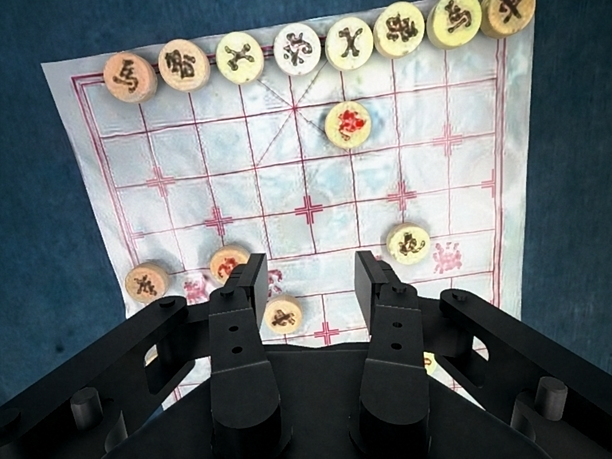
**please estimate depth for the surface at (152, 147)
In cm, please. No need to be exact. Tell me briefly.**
Roughly 19 centimeters from the viewpoint.

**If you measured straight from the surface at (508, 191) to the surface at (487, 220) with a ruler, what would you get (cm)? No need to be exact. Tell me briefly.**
Roughly 2 centimeters.

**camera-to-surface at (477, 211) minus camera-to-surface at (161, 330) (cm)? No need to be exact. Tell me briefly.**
Around 11 centimeters deeper.

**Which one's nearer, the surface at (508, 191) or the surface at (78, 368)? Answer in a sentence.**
The surface at (78, 368) is closer.

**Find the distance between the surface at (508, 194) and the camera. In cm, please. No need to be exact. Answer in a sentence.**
The depth is 21 centimeters.

